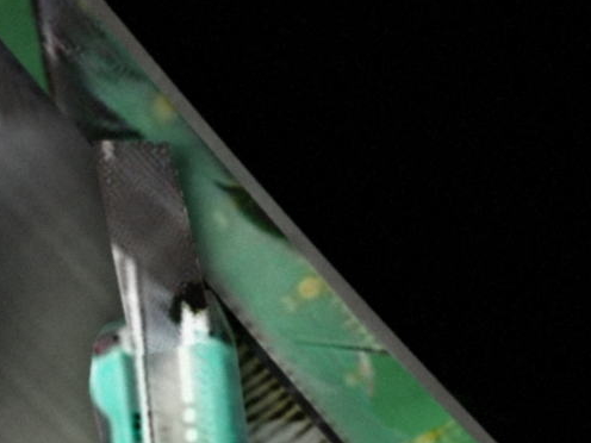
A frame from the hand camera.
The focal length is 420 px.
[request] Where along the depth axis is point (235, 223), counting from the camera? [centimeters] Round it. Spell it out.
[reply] Nine centimetres.
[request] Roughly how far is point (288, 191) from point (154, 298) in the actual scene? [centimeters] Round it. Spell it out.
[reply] Five centimetres.
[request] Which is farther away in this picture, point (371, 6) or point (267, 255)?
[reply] Point (267, 255).
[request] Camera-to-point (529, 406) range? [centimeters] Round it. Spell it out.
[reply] Five centimetres.
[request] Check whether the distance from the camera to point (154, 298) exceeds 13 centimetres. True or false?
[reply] False.
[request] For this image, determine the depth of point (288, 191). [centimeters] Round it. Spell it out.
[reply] Four centimetres.
